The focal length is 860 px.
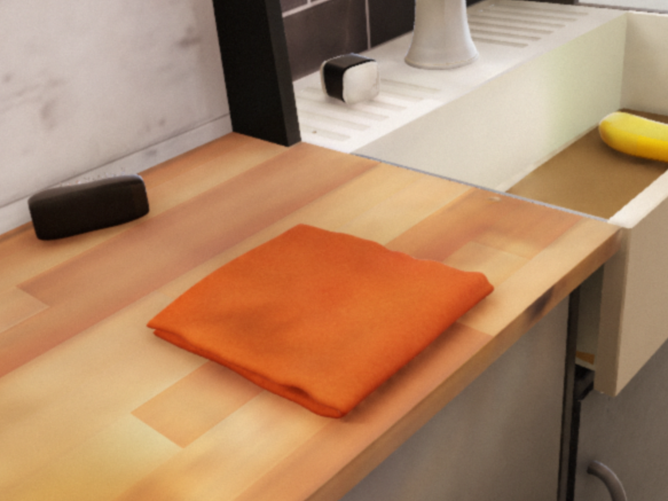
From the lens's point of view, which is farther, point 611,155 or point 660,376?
point 611,155

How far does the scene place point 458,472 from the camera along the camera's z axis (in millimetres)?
392

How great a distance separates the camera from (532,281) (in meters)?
0.37

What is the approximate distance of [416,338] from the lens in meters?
0.32

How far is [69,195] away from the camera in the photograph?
1.405ft

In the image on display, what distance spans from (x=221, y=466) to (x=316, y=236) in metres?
0.14

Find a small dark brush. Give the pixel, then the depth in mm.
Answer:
(95, 210), 435 mm

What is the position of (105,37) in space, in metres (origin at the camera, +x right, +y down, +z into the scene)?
(-0.126, -0.118, 0.466)

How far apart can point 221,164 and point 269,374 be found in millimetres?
224

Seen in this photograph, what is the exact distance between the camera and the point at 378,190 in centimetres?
46.2

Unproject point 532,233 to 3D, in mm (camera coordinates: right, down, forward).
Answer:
(93, -8, 409)

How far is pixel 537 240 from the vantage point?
40.3 cm

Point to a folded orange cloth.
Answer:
(245, 315)

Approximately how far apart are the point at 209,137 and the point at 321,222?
143 mm

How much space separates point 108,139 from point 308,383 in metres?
0.25

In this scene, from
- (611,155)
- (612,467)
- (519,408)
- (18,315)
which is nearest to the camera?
(18,315)

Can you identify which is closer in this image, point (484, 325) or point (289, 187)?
point (484, 325)

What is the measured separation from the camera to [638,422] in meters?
0.57

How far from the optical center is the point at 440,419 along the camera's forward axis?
36.4 centimetres
